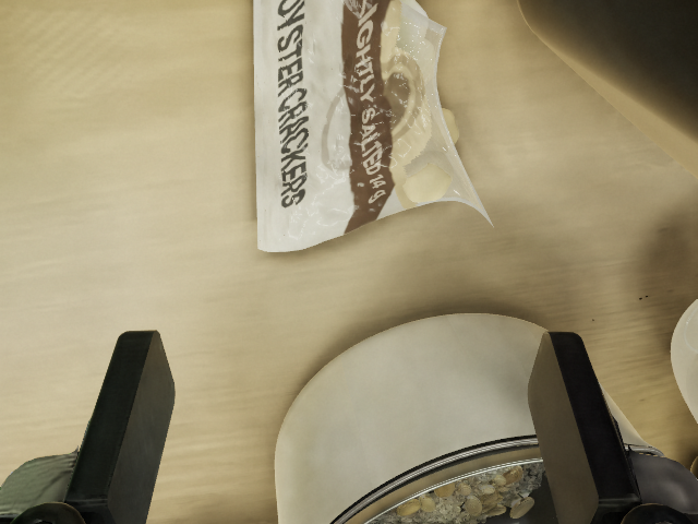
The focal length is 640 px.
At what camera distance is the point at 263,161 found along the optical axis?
22.2 cm

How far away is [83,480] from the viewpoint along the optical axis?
0.100 m

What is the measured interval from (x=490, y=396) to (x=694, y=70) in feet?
0.468

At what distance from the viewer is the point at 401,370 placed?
0.250m

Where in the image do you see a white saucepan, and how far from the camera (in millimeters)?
[364,452], 229 millimeters

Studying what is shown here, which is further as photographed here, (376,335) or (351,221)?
(376,335)

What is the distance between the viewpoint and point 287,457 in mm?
271

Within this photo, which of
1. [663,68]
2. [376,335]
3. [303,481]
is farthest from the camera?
[376,335]

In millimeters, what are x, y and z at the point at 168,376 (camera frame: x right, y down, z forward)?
(-38, 24, 134)

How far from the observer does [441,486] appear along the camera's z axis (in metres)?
0.201

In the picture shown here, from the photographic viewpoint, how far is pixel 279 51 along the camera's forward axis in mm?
202

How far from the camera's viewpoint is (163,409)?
0.130 m

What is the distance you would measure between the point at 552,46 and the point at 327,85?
68 mm

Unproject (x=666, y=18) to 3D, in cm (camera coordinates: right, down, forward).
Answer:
(5.9, -4.5, 12.0)

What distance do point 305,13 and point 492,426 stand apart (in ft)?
0.481

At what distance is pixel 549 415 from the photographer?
124 mm

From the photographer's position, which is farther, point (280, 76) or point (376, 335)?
point (376, 335)

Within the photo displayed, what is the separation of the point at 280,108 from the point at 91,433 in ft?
0.431
